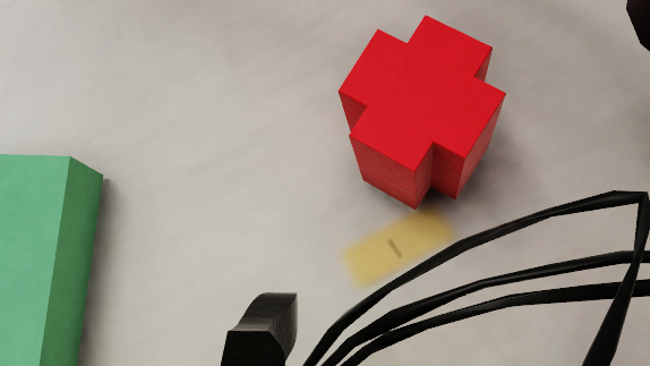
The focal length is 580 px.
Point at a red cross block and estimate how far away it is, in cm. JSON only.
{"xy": [408, 134], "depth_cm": 15.3}
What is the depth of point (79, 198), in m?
0.198
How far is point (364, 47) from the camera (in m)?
0.205
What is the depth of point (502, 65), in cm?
19.5
